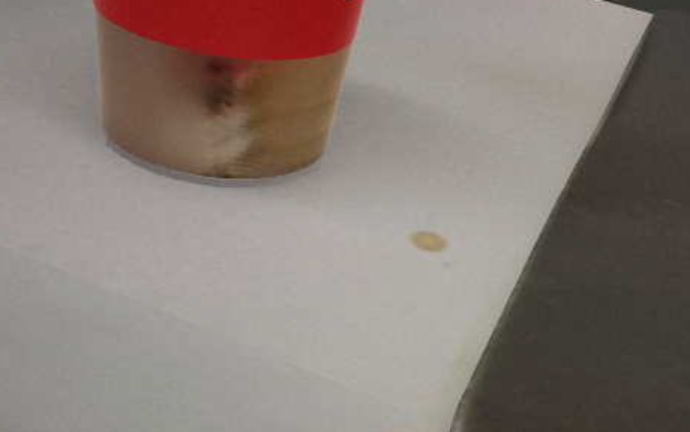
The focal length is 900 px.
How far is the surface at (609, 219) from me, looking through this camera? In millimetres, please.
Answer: 230 mm
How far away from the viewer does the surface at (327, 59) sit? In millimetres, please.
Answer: 210 mm
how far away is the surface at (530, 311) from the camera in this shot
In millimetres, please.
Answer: 186 mm
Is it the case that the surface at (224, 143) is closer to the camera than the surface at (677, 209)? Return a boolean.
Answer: true
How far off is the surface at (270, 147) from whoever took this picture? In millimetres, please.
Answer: 213 mm
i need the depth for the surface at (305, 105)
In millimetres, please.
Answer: 212 mm
